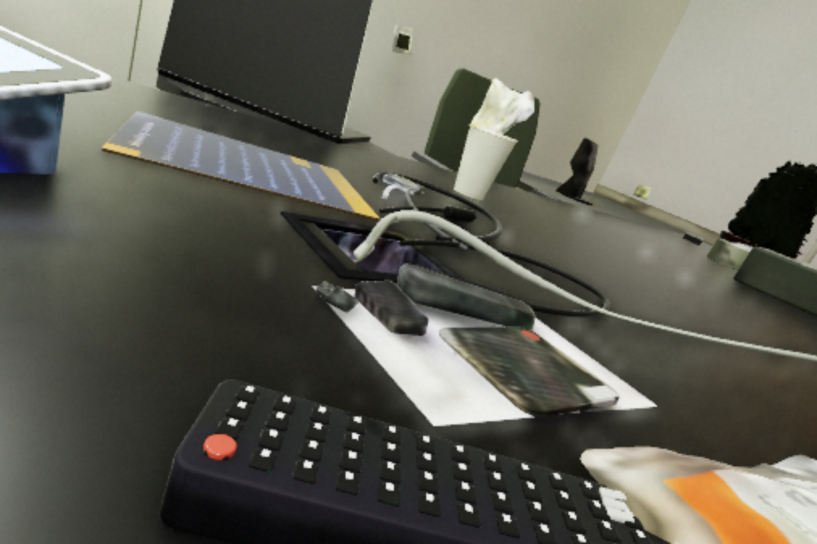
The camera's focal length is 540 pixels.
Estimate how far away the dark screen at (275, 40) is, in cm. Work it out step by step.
Real span ≈ 38.2 cm
Opposite edges: (171, 8), (358, 66)
Apparent span = sqrt((358 - 171)^2 + (66 - 8)^2) = 196 px
Depth = focal length * real span / apparent span = 540 * 38.2 / 196 = 105.2 cm
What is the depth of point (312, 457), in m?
0.164
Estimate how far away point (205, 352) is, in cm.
23.0
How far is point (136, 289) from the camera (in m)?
0.258
